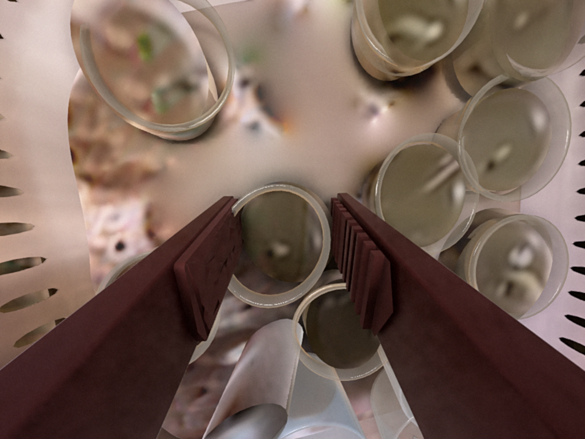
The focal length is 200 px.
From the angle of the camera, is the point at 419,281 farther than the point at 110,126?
No

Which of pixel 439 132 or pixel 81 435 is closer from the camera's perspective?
pixel 81 435

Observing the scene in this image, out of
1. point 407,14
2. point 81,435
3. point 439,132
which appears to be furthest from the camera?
point 439,132

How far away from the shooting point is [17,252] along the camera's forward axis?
6.8cm

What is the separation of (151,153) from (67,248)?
5.0 centimetres

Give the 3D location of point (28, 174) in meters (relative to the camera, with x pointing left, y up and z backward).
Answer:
(0.095, 0.016, -0.070)

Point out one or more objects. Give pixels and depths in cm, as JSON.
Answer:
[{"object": "small round container", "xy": [284, 238], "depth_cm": 7.8}]

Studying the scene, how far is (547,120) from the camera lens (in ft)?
0.247

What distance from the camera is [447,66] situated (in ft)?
0.284

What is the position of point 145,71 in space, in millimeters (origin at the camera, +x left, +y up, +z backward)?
(47, 48, -63)

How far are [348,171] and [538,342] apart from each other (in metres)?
0.075

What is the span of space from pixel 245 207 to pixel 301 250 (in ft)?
0.093

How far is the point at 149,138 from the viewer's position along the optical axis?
0.077 meters

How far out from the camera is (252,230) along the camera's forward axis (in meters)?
0.079

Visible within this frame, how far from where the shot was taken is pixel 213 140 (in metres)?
0.080

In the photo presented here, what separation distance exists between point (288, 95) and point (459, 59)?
6.9cm

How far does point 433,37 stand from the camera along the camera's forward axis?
0.217ft

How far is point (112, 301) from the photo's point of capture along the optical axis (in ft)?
0.088
